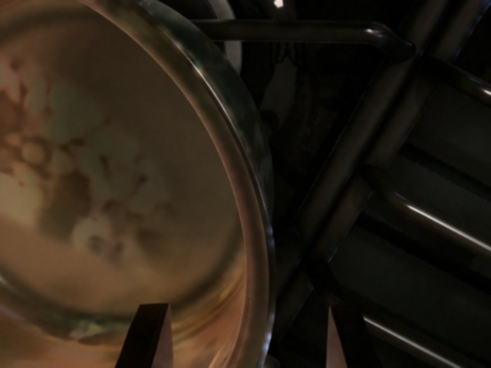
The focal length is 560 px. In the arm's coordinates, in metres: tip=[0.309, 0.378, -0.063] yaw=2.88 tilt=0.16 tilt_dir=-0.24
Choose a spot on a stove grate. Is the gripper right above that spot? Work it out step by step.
Stove grate: pixel (372, 162)
Going straight down, the gripper lands at: (260, 293)
Gap right in the picture ≈ 0.036 m
Gap up in the picture ≈ 0.006 m
Picture right, in the arm's axes = (cos(yaw), sin(yaw)) = (cos(2.88), sin(2.88)) = (-0.966, 0.259)
Picture up, in the arm's axes = (-sin(yaw), cos(yaw)) = (-0.259, -0.966)
Move = gap right * picture right + gap up * picture up = 0.036 * (-0.966, 0.259) + 0.006 * (-0.259, -0.966) = (-0.036, 0.004) m
New position = tip + move = (0.309, 0.378) + (-0.036, 0.004) = (0.273, 0.382) m
Distance to move = sqrt((-0.036)^2 + 0.004^2) = 0.036 m
Lined up (within 0.02 m)? 0.036 >= 0.02, so no
